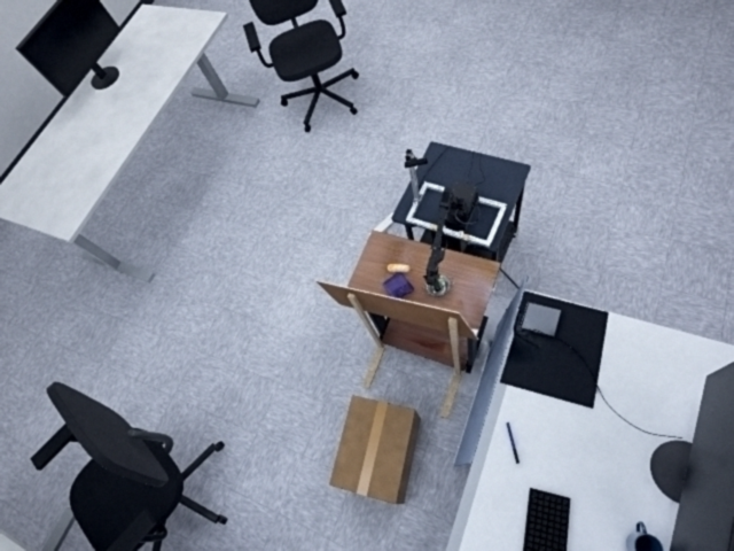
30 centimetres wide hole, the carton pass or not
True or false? False.
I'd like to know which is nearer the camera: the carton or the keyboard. The keyboard.
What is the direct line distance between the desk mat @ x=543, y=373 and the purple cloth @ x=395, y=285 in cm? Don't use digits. Sixty-eight centimetres.
